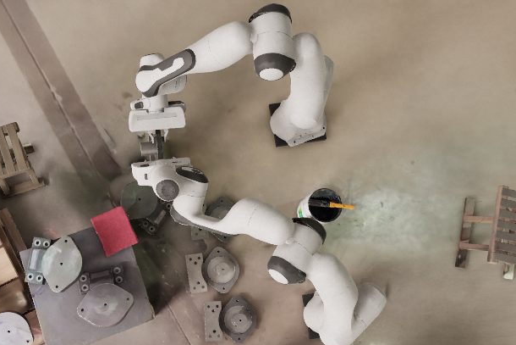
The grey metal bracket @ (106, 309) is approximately 0.16 metres in width.
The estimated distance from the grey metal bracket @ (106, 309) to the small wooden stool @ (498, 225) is 1.40 metres.
